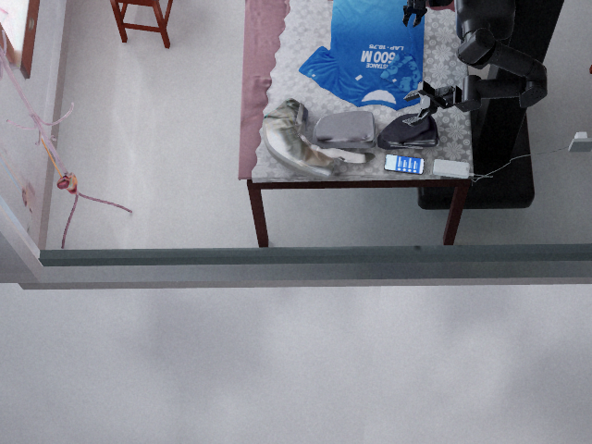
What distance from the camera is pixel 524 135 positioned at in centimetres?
500.2

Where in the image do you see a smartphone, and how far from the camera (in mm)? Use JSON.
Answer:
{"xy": [410, 165], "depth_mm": 4288}

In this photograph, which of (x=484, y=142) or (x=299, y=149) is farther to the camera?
(x=484, y=142)

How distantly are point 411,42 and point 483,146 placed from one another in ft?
2.14

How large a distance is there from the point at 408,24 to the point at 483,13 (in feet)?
2.80

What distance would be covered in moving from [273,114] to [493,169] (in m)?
1.23

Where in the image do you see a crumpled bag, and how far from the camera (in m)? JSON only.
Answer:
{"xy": [289, 117], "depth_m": 4.327}

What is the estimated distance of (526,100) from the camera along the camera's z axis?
3886 millimetres

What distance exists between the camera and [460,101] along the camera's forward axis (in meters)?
4.00

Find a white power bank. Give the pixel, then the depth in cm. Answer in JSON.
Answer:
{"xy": [455, 169], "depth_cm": 425.2}

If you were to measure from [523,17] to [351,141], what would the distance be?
89.1 centimetres

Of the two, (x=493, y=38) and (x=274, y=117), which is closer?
(x=493, y=38)

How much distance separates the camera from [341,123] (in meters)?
4.32

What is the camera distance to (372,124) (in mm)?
4315

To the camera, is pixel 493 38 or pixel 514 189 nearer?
pixel 493 38

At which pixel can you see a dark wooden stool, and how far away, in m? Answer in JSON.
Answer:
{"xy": [159, 18], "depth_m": 5.317}

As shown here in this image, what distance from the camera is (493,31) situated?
3.85 m

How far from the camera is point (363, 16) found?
4612 mm

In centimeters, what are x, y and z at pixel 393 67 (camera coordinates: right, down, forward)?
(43.6, -68.8, 448.5)

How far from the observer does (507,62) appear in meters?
3.77

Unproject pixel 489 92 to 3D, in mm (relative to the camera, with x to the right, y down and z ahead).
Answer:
(760, -506, 3937)
